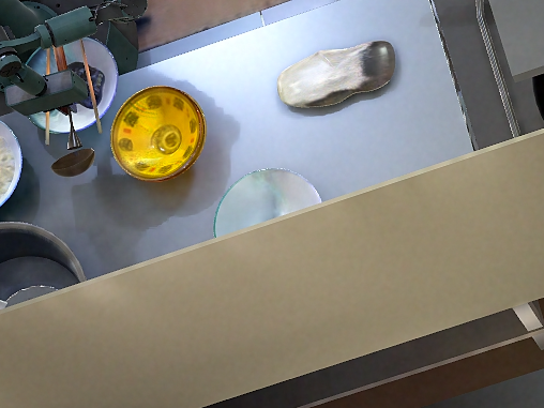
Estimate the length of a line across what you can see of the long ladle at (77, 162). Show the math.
Actual size ≈ 9.4 cm
Edges: (52, 171), (95, 157)
Size in pixels = √((95 - 52)² + (171 - 157)²) = 45 px
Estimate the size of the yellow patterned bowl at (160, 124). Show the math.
Actual size ≈ 21.1 cm
Edges: (121, 168), (191, 98)
Size in pixels = √((191 - 121)² + (168 - 98)²) = 99 px
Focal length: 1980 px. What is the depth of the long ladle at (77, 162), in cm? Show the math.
Distance = focal length · actual size / size in pixels = 1980 · 9.4 / 45 = 413.6 cm
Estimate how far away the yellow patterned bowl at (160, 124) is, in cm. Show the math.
Distance = focal length · actual size / size in pixels = 1980 · 21.1 / 99 = 422.0 cm
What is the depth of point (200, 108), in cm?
424.1
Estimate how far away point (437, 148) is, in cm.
418.0
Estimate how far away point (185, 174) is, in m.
4.29
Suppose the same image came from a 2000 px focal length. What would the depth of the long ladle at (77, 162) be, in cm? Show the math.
Distance = focal length · actual size / size in pixels = 2000 · 9.4 / 45 = 417.8 cm
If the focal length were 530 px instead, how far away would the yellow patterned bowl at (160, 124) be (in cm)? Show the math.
Distance = focal length · actual size / size in pixels = 530 · 21.1 / 99 = 113.0 cm
